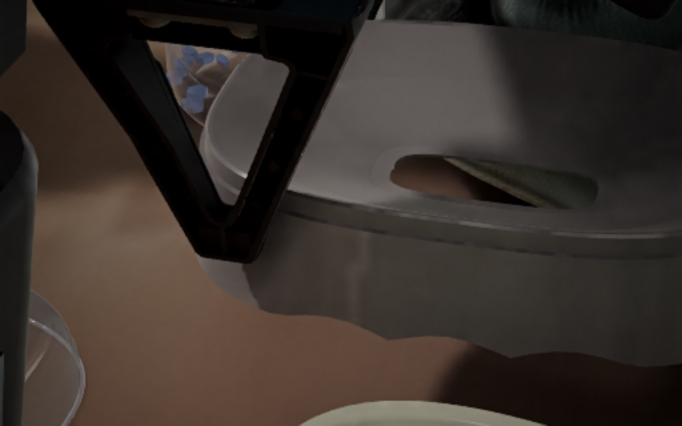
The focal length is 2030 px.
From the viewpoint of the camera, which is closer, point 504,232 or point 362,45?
point 504,232

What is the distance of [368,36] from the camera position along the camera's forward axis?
512 mm

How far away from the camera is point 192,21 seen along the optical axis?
403mm

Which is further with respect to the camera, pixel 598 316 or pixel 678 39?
pixel 678 39

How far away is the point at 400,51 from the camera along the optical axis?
0.511 m

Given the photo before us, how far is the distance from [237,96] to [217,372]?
0.302 ft

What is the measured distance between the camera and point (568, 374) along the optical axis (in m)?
0.546

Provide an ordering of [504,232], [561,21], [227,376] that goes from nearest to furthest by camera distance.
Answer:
1. [504,232]
2. [227,376]
3. [561,21]

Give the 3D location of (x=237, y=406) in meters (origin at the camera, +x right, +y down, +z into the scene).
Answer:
(-0.027, 0.051, 0.533)

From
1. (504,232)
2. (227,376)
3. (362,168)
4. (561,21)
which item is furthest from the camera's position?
(561,21)

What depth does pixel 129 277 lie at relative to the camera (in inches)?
22.83

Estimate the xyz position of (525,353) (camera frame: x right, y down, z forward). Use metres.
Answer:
(0.041, 0.031, 0.446)

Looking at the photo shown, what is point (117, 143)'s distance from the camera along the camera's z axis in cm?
63.8

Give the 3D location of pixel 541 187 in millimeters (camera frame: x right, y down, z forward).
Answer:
(58, -8, 589)

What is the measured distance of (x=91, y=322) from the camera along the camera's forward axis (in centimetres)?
56.2

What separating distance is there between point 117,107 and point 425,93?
0.327ft

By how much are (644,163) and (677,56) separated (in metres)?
0.032

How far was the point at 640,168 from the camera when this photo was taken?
0.481m

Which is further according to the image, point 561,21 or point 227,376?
point 561,21

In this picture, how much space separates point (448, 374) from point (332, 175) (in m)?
0.092

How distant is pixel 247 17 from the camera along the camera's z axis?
0.398 m

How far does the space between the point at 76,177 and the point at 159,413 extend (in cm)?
11.6

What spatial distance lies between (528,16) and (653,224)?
15.8 centimetres
